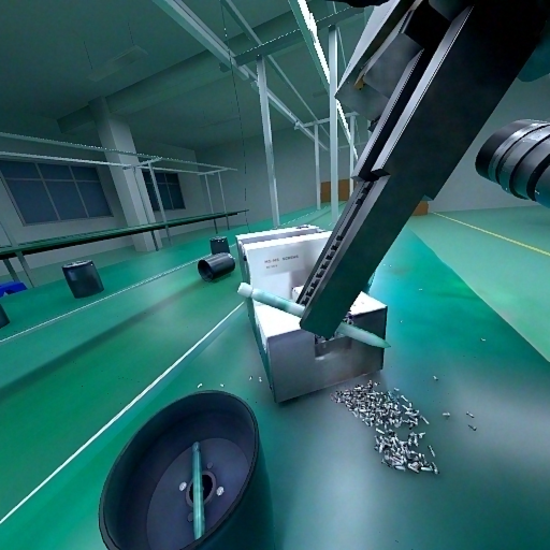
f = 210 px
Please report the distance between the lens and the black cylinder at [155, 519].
10.3 cm.
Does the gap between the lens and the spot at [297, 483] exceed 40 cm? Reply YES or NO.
NO.
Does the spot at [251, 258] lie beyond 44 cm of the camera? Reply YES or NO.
NO.
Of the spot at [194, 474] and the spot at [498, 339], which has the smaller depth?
The spot at [194, 474].
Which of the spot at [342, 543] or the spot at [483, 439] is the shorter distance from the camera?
The spot at [342, 543].
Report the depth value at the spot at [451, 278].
46.3 cm.
